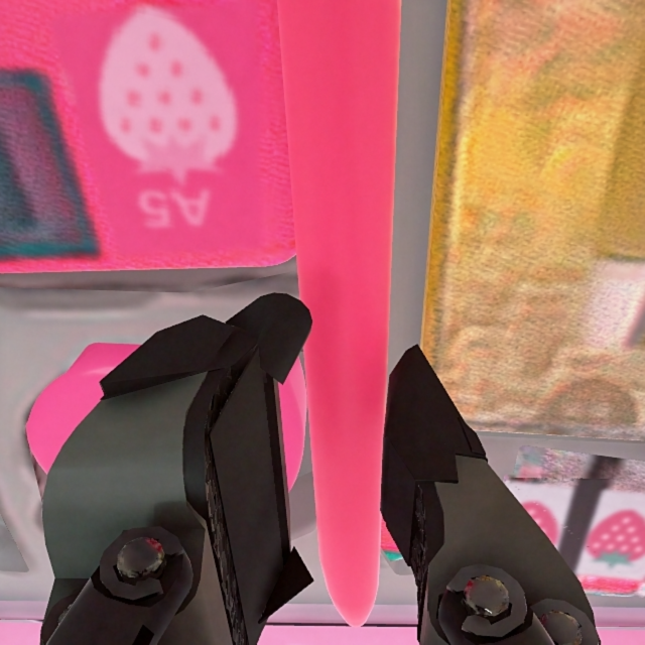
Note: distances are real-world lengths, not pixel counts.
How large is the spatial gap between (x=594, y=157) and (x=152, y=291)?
0.315 feet

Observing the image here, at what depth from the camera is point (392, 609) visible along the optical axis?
0.782 ft

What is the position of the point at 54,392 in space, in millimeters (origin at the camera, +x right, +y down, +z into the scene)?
(-68, 18, 180)

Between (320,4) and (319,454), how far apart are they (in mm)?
85

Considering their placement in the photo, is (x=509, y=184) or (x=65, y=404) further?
(x=65, y=404)

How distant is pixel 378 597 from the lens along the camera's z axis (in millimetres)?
237

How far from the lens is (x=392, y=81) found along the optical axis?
0.095 metres

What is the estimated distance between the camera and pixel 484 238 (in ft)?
0.467

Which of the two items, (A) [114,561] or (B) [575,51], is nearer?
(A) [114,561]

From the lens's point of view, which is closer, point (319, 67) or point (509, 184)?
point (319, 67)

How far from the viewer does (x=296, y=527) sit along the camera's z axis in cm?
22.1

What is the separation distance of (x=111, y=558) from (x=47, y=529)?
0.048 ft

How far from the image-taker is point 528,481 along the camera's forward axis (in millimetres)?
195

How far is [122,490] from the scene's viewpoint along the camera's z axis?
0.276 ft

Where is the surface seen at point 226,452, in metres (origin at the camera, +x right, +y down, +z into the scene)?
(-0.012, 0.017, 0.092)

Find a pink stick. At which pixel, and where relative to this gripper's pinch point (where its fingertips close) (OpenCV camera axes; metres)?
(331, 93), offset (-0.003, -0.041, -0.040)

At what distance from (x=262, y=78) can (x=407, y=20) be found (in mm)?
27

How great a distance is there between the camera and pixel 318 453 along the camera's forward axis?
0.141 meters
